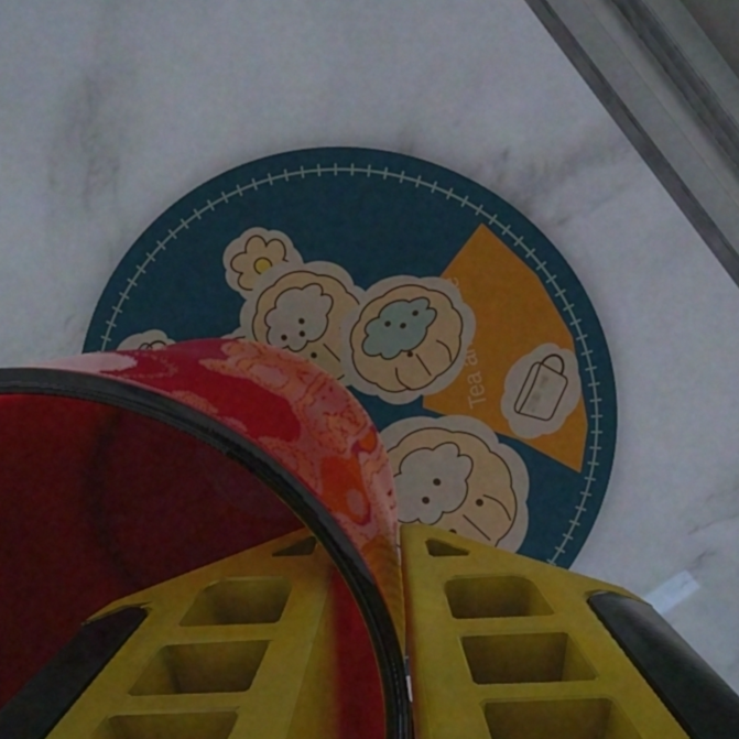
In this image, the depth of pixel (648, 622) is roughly 5.7 cm.
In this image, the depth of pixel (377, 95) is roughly 17.9 cm.
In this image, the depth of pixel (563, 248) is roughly 18.0 cm.
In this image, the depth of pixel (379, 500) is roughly 9.6 cm.
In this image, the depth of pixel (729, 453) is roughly 18.4 cm.
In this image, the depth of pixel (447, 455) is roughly 19.0 cm.
